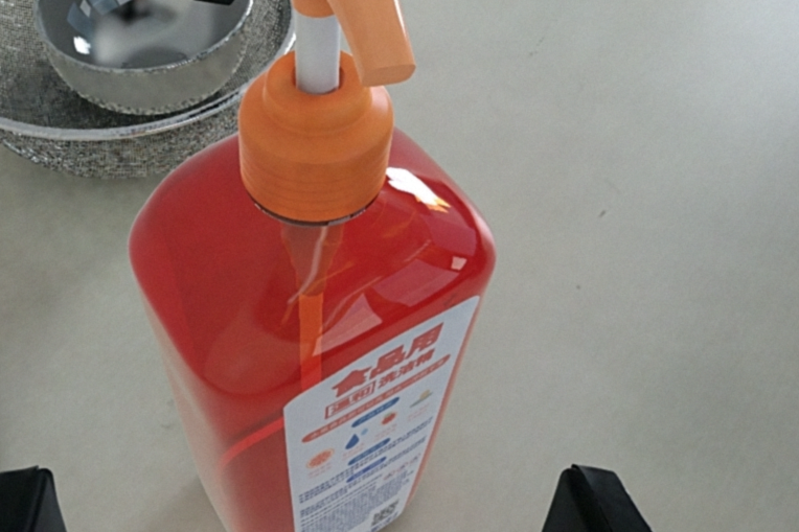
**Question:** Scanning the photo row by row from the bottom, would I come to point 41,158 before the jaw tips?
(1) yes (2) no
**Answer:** (2) no

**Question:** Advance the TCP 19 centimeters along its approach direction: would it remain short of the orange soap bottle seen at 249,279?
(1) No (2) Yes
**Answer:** (1) No

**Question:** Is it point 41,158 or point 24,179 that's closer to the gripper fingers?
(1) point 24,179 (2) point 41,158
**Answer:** (2) point 41,158

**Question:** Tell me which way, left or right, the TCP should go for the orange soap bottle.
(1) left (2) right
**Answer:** (1) left

